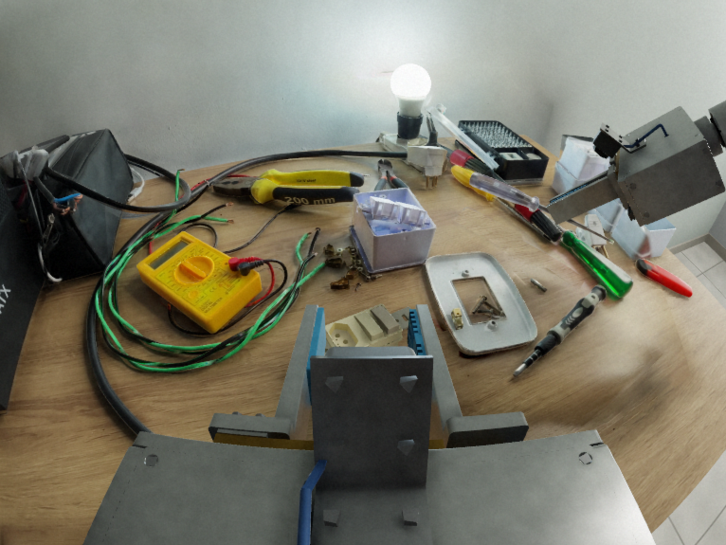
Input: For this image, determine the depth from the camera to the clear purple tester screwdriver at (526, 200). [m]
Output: The clear purple tester screwdriver at (526, 200) is at a depth of 0.368 meters.
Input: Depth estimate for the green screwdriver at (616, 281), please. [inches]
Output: The green screwdriver at (616, 281) sits 14.5 inches from the camera.
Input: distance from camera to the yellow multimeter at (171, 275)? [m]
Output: The yellow multimeter at (171, 275) is at a depth of 0.339 meters.
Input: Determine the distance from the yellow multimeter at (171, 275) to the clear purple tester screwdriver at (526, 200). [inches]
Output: From the yellow multimeter at (171, 275) to the clear purple tester screwdriver at (526, 200) it is 14.6 inches.
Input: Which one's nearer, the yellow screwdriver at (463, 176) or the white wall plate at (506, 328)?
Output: Between the yellow screwdriver at (463, 176) and the white wall plate at (506, 328), the one closer to the camera is the white wall plate.
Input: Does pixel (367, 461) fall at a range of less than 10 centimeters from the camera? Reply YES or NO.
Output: YES
